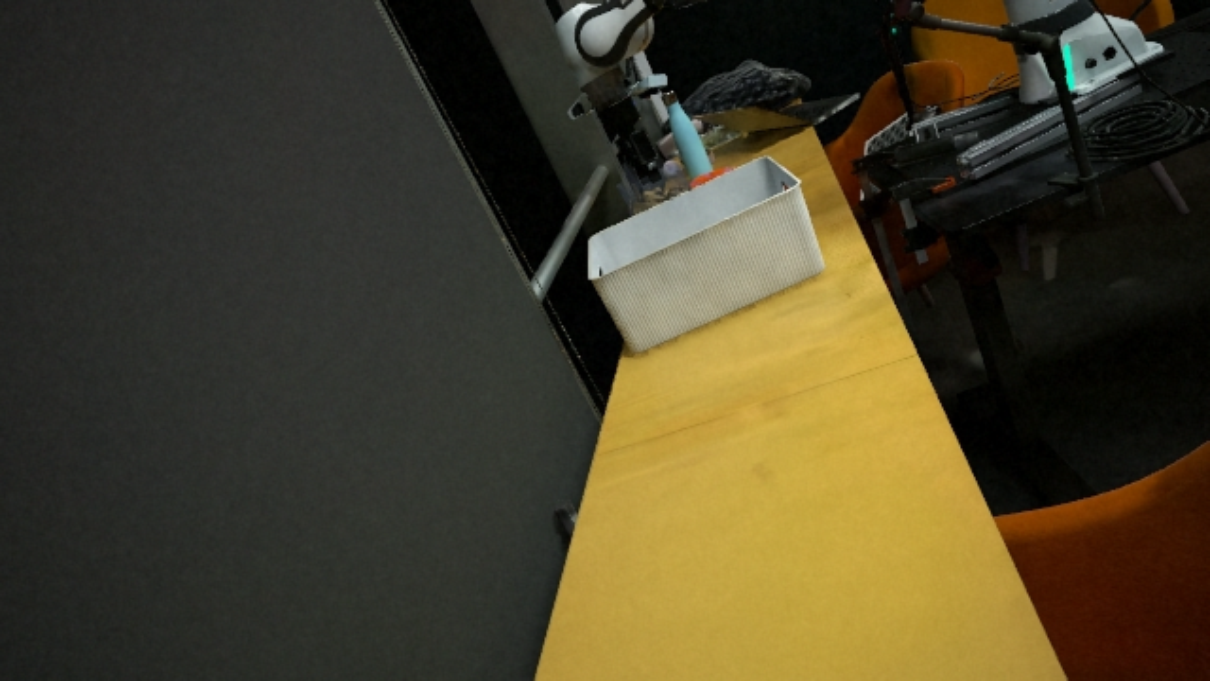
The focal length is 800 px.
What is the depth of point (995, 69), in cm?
271.4
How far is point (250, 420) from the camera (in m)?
0.627
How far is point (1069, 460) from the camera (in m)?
1.755
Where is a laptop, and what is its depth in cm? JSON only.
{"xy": [777, 120], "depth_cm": 228.1}
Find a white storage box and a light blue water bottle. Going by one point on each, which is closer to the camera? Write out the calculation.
White storage box: pixel (687, 250), depth ≈ 131.5 cm
Light blue water bottle: pixel (685, 133), depth ≈ 220.1 cm
Comparison: 131.5 < 220.1
Closer to the camera: white storage box
